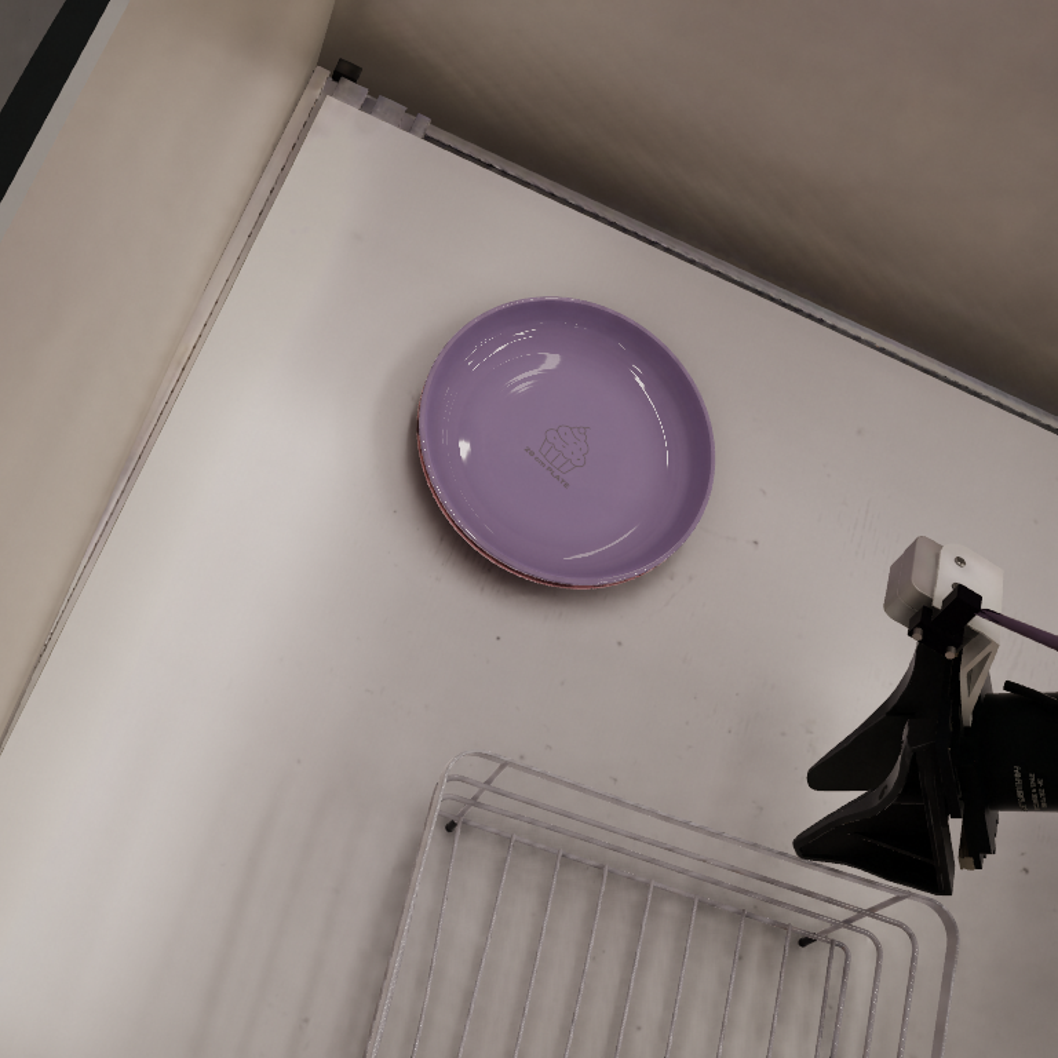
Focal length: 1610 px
<question>Quick check: the purple plate at pixel (x=576, y=452) wider than 4 inches? Answer in JSON.</question>
<answer>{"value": true}</answer>
<question>Calculate the distance from the purple plate at pixel (x=576, y=452) to the white wire dish rack at pixel (x=398, y=938). Report lengths in inches. Answer in JSON.</question>
<answer>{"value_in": 14.3}</answer>
<question>Given the purple plate at pixel (x=576, y=452) and the white wire dish rack at pixel (x=398, y=938), return the one closer to the camera. Answer in JSON.</question>
<answer>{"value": "white wire dish rack"}</answer>
